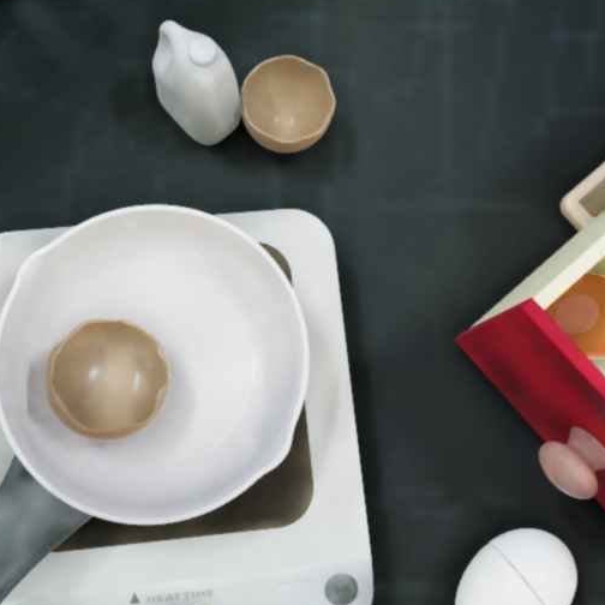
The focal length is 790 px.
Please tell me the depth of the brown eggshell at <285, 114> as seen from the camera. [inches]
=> 14.7 inches
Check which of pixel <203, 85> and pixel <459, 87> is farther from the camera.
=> pixel <459, 87>
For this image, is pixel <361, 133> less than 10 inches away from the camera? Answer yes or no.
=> no
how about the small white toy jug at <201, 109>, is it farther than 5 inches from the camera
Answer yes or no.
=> yes
